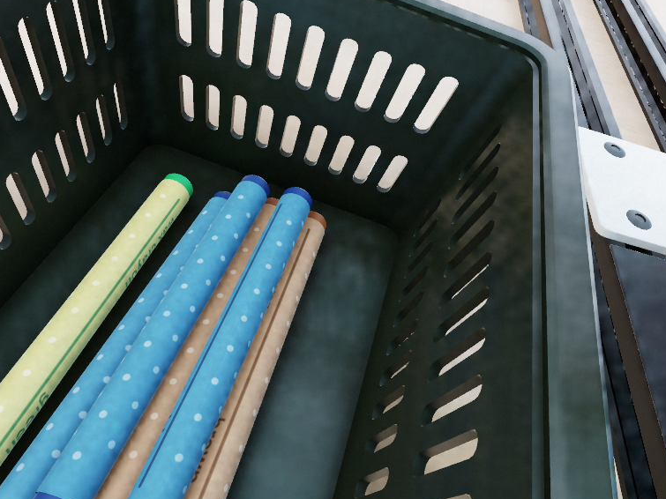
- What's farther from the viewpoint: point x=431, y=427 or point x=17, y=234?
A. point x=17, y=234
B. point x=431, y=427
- A. point x=17, y=234
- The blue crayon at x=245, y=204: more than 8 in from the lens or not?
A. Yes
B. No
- B. No
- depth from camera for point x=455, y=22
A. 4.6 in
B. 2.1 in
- A. 4.6 in
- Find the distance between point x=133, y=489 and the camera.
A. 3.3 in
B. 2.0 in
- A. 3.3 in
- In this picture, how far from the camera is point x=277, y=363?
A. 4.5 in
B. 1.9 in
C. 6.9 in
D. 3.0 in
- A. 4.5 in
